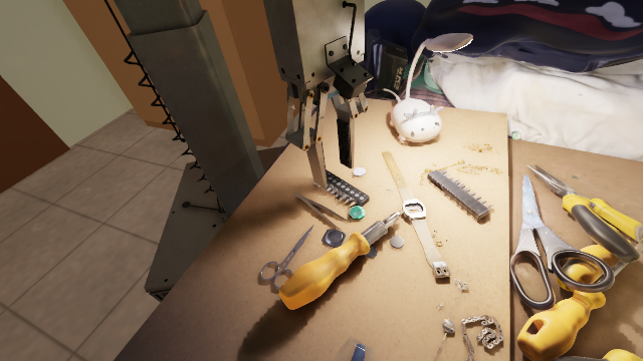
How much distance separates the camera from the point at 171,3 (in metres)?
0.500

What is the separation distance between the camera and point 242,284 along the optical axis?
30.8 centimetres

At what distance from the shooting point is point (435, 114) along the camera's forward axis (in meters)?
0.428

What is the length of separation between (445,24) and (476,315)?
522 mm

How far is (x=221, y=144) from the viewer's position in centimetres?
71.1

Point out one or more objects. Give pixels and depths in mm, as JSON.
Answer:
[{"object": "yellow screwdriver", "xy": [312, 281], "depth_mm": 267}, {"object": "watch", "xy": [415, 217], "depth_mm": 338}, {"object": "needle nose pliers", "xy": [579, 207], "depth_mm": 316}, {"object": "labelled black bit strip", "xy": [351, 195], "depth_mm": 372}, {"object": "dark box", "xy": [395, 59], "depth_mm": 532}, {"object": "scissors", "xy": [528, 245], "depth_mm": 301}]

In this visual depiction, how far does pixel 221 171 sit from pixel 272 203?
439 millimetres

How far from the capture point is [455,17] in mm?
535

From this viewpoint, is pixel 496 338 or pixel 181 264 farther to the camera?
pixel 181 264

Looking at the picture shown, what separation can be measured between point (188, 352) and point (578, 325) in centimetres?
35.3

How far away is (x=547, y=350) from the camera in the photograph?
222 mm

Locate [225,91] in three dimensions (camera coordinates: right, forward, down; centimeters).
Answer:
(-22.5, 64.0, -20.8)

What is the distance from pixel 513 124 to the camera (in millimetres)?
469

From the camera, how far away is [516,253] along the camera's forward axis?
0.992 ft

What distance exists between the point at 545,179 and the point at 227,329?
0.440 meters

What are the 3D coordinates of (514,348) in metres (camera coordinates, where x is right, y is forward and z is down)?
(0.175, 0.246, 0.152)

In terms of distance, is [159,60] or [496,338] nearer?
[496,338]

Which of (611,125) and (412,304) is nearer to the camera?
(412,304)
